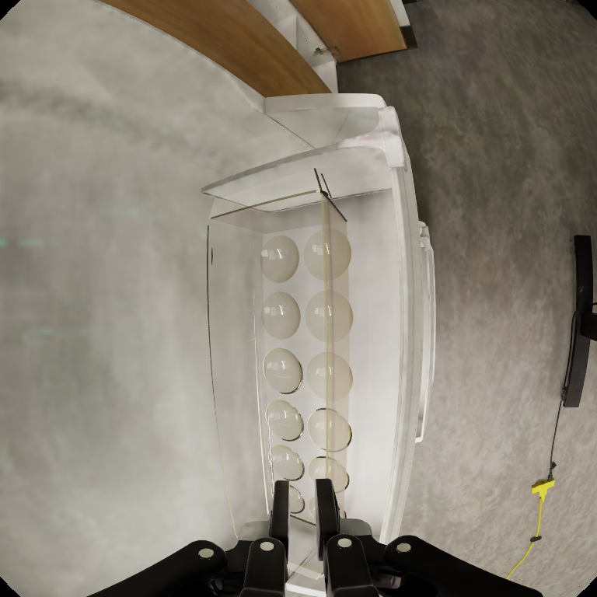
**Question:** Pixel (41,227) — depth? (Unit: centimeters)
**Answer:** 11.8 centimeters.

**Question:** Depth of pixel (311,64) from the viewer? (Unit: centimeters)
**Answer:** 109.5 centimeters.

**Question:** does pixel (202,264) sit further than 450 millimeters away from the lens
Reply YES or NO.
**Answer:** NO.

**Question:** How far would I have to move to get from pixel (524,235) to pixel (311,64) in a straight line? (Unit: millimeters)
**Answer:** 1278 millimeters.

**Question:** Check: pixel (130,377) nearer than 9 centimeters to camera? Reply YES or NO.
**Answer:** NO.

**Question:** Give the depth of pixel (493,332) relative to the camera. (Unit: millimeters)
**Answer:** 858 millimeters.

